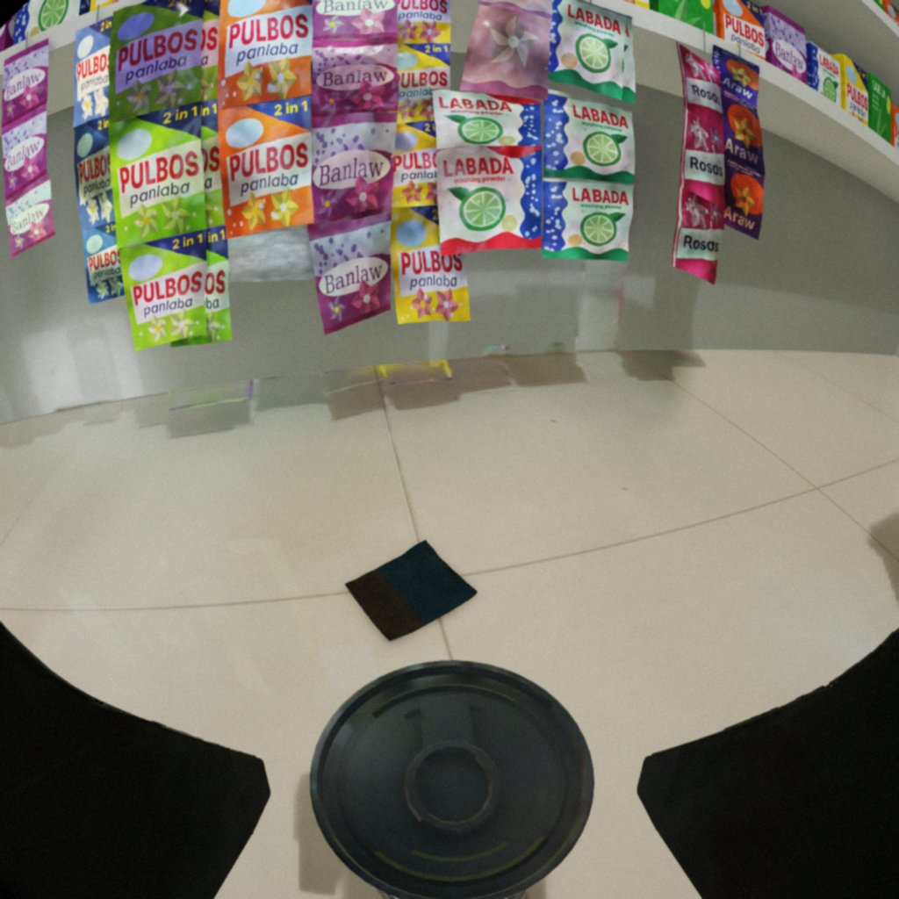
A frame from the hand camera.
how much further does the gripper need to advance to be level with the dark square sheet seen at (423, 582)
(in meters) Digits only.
0.334

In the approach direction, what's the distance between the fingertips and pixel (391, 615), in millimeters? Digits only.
302

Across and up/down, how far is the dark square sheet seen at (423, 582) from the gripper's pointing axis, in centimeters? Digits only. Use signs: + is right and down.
-2.5, 5.1

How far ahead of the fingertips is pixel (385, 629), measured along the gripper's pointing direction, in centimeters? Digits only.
28.9

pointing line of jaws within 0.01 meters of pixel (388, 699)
no

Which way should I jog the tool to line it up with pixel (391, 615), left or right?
left

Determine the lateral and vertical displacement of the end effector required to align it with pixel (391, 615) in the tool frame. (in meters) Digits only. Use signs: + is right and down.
-0.052, 0.073

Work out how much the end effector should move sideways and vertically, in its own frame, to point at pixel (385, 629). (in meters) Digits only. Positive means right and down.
-0.055, 0.082

